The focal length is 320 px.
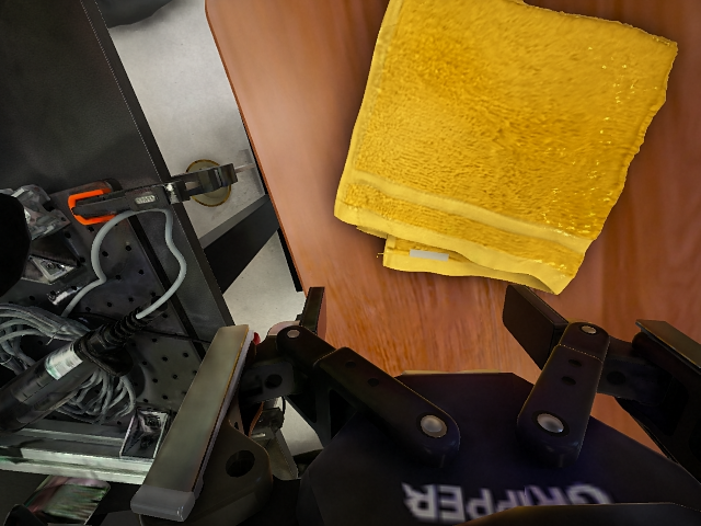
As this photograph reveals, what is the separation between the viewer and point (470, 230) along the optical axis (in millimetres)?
230

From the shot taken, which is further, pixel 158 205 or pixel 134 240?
pixel 134 240

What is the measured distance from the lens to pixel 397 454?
0.229ft

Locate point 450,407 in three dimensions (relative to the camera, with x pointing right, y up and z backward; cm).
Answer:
(2.5, -3.7, -8.2)

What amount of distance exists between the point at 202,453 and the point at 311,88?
0.221m

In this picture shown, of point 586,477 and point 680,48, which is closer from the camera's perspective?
point 586,477

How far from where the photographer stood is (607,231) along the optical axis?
248 mm

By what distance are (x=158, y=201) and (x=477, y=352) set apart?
300 mm

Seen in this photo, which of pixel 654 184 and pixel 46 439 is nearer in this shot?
pixel 654 184

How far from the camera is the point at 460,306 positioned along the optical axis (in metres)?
0.278

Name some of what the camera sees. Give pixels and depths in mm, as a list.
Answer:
- grey cable [67,324]: 317 mm
- black cylinder [57,388]: 325 mm
- yellow towel [500,174]: 218 mm

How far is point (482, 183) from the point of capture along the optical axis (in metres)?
0.219

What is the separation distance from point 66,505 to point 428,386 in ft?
1.845

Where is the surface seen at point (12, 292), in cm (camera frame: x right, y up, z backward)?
(-34.5, -3.0, -32.9)

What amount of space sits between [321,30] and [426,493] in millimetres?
244

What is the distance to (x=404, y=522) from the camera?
0.058m

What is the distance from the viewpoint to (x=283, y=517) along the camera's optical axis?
0.211 ft

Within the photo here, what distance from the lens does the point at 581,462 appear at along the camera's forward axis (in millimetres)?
67
